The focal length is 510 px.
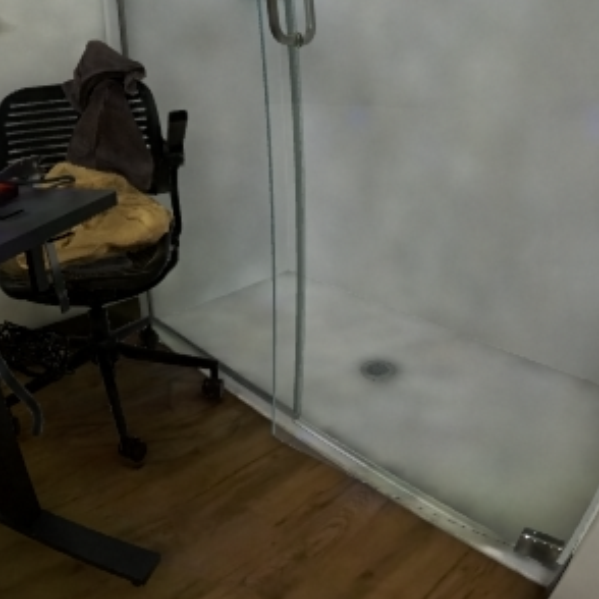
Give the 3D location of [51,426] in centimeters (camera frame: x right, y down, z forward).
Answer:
(-65.4, 37.5, 125.6)

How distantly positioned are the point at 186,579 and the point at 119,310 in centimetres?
104.7

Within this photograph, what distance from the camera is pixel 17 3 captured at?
1095mm

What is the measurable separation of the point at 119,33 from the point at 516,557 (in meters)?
1.76

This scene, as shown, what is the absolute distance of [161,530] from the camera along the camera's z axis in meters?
0.99

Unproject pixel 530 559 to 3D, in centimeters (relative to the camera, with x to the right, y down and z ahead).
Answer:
(50.2, 54.0, 90.3)

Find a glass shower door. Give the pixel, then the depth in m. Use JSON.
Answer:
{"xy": [536, 164], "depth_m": 0.678}

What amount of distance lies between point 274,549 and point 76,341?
82.2 centimetres

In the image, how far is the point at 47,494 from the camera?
1.04 m

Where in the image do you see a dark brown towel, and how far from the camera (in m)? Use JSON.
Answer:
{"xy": [98, 149], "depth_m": 1.241}

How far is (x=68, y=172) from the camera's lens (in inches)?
45.63

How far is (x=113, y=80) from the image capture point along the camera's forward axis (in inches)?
46.64

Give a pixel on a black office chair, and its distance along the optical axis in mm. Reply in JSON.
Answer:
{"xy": [78, 284], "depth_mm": 954}

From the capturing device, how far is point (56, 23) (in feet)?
3.95

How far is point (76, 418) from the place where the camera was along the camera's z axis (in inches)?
51.23

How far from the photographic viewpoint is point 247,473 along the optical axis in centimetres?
117.3
